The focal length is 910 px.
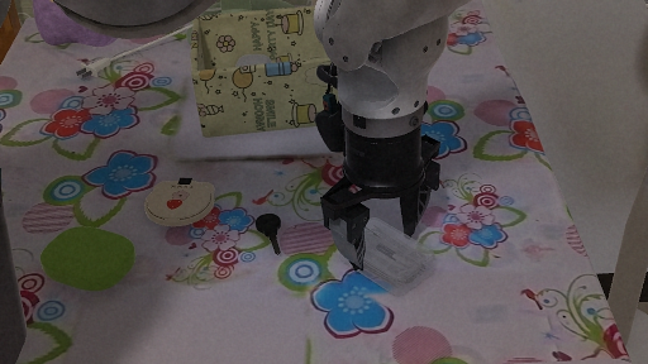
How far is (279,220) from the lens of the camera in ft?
3.250

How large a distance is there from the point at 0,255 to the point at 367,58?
0.323 m

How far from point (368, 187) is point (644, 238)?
914 mm

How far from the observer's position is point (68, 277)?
91.8 centimetres

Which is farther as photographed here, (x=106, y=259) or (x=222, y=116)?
(x=222, y=116)

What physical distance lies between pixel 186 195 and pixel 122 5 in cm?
57.9

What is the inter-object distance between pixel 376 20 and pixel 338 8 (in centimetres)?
4.3

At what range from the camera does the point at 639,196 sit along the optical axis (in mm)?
1559

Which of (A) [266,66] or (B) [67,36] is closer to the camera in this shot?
(A) [266,66]

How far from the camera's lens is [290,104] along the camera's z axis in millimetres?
1134

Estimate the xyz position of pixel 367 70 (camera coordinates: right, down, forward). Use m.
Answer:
(0.040, -0.103, 0.834)

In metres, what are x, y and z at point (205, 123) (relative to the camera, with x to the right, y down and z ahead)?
(-0.148, -0.074, 1.135)

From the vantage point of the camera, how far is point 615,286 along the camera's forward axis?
1675 millimetres

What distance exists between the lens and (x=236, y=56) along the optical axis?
1.248 m

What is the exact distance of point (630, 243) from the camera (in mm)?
1605

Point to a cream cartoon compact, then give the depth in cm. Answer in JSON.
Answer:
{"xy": [198, 204], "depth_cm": 101.9}

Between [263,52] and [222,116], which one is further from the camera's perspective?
[263,52]

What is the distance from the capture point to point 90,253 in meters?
0.939
